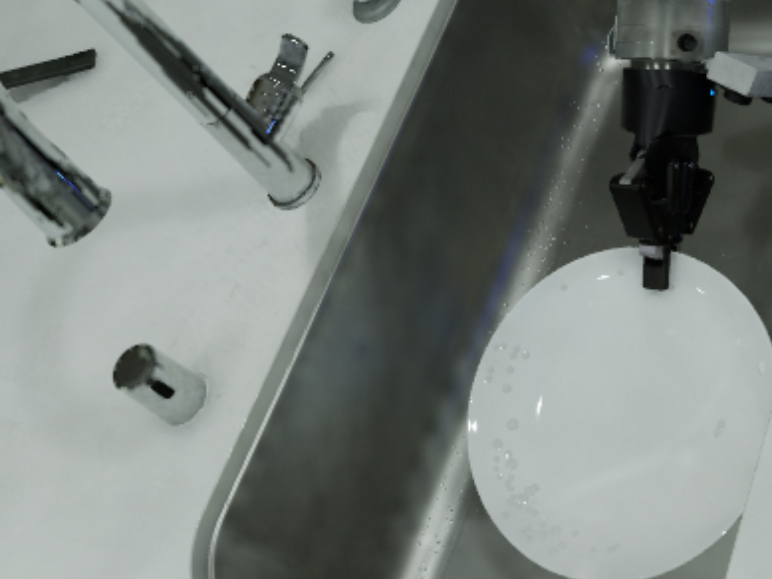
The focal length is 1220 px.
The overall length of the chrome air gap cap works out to 2.9 inches.
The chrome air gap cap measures 1.7 inches across.
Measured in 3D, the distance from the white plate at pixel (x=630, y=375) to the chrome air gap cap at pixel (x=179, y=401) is 14.0 inches.
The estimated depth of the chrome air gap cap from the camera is 37.4 inches.
